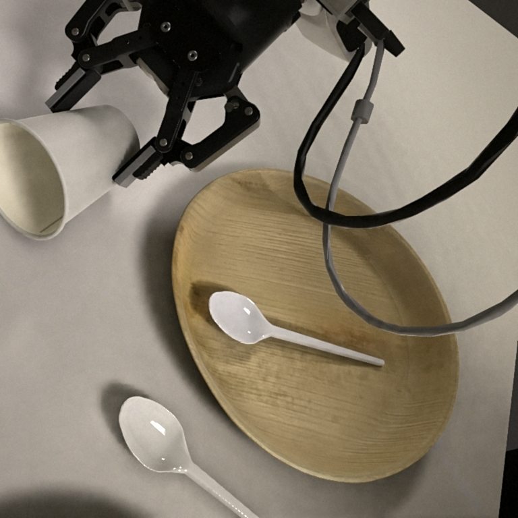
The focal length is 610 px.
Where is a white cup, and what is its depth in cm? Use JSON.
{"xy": [77, 159], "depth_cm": 37.6}
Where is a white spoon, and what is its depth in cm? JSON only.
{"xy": [152, 432], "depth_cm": 38.4}
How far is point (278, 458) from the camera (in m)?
0.39
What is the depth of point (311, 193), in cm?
52.5
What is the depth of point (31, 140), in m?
0.42
